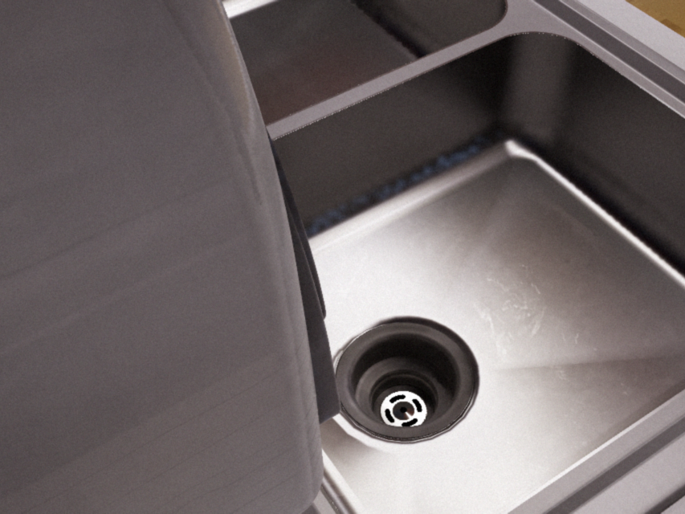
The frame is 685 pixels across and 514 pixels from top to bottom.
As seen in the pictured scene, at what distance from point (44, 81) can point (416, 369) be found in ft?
2.109

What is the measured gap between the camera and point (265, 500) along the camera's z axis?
25.7 cm

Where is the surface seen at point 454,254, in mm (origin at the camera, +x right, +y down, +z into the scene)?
(102, -2, 793)

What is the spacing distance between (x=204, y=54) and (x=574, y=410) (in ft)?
1.931

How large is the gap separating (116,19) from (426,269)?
0.660 meters

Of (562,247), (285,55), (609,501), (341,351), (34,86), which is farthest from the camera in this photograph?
(285,55)

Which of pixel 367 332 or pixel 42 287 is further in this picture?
pixel 367 332

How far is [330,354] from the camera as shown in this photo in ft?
0.913

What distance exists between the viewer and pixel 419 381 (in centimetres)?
75.9

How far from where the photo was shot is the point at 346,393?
70.8 cm

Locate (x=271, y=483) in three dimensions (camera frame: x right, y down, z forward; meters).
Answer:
(-0.021, 0.065, 0.252)

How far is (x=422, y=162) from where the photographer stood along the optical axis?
838 millimetres

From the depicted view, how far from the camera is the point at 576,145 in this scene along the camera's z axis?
84.4 cm

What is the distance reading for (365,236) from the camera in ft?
2.654

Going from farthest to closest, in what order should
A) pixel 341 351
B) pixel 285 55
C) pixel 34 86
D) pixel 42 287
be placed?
pixel 285 55, pixel 341 351, pixel 42 287, pixel 34 86

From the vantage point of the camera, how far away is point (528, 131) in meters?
0.873

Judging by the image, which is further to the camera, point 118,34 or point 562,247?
point 562,247

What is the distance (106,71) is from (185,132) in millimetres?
20

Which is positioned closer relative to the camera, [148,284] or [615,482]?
[148,284]

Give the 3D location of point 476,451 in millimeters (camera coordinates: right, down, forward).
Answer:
(102, 148, 662)

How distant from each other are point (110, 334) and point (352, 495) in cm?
49.3

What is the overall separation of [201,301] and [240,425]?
0.051 m

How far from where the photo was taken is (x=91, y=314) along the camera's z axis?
170mm
